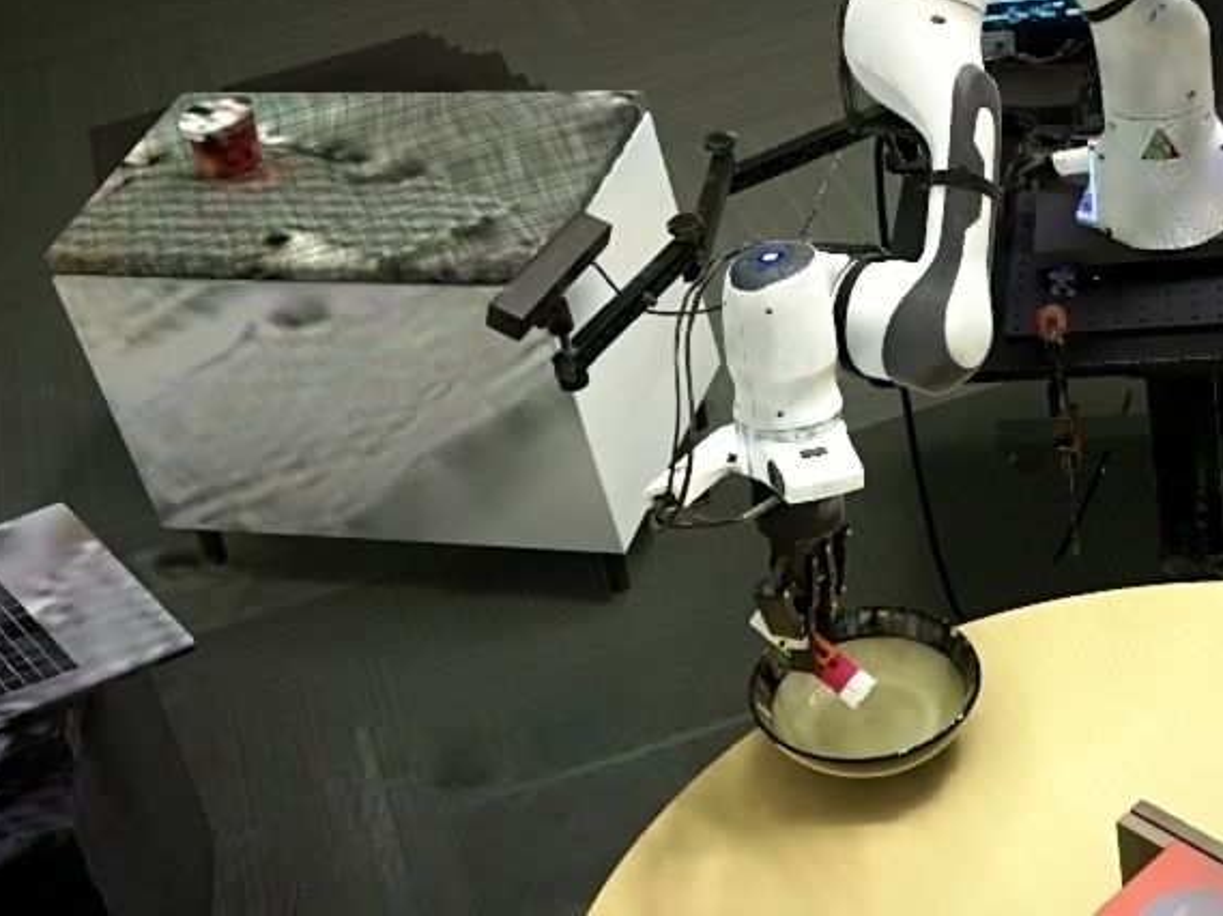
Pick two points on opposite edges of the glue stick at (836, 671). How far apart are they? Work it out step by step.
True size ≈ 5.2 cm
Edges: (816, 655), (865, 695)
Size in the image = √((865 − 816)² + (695 − 655)²) = 63 px
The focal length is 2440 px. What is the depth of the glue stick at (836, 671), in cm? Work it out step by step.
Depth = focal length × true size / size in the image = 2440 × 5.2 / 63 = 201.4 cm
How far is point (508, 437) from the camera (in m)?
3.372
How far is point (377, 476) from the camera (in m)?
3.490
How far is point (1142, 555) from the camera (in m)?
3.396
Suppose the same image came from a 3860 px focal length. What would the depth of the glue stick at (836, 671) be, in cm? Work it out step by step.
Depth = focal length × true size / size in the image = 3860 × 5.2 / 63 = 318.6 cm
